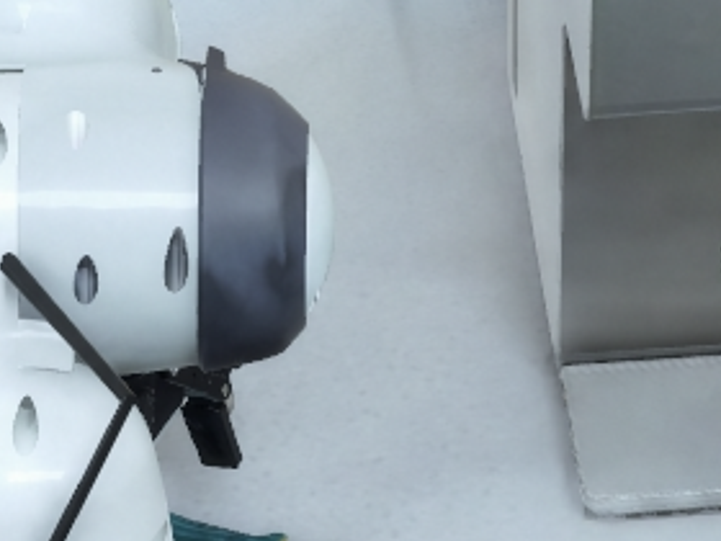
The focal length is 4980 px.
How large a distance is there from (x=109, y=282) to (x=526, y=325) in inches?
33.84

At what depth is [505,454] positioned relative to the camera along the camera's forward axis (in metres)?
2.510

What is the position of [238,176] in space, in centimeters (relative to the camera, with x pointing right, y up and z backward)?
(-4.3, 3.3, -174.3)

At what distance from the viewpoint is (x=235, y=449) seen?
7.945ft

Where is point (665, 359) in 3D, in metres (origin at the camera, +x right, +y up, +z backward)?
(0.155, -0.045, -2.526)

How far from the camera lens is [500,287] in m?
2.604

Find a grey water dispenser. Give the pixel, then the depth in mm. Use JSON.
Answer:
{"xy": [647, 81], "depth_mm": 2289}

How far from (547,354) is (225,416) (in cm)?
22.5

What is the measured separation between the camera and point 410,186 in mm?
2664

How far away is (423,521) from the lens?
8.121 feet

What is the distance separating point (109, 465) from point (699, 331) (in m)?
0.849

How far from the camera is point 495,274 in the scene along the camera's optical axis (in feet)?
8.567

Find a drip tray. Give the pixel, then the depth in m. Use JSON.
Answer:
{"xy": [701, 403], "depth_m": 2.502}

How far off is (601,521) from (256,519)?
171 mm

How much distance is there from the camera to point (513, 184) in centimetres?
266.5

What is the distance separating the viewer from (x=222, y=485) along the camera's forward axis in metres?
2.496
